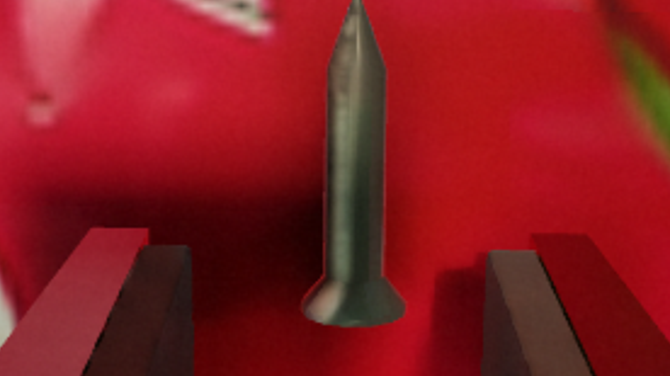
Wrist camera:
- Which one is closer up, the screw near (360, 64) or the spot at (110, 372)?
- That's the spot at (110, 372).
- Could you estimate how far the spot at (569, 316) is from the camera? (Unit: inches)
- Estimated at 2.7 in.
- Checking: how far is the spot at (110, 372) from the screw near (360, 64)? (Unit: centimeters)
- It's about 3.6 cm.
